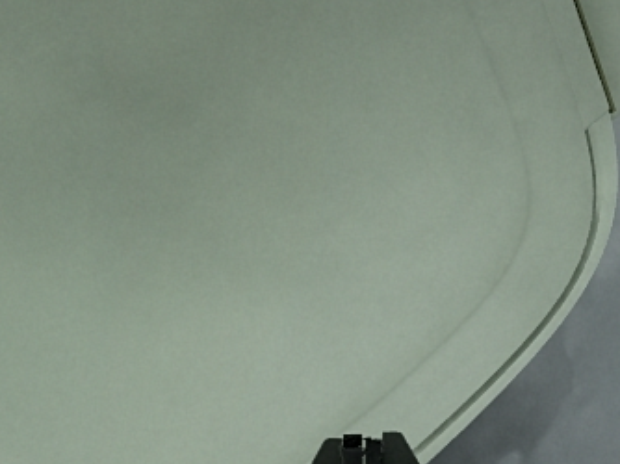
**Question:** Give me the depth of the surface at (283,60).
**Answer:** ~176 mm

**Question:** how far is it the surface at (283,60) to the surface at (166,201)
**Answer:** ~43 mm

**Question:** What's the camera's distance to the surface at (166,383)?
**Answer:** ~177 mm

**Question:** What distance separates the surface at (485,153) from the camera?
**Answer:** ~203 mm

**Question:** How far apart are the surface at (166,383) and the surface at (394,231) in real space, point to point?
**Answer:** ~72 mm

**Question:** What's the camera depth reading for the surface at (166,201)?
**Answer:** ~170 mm

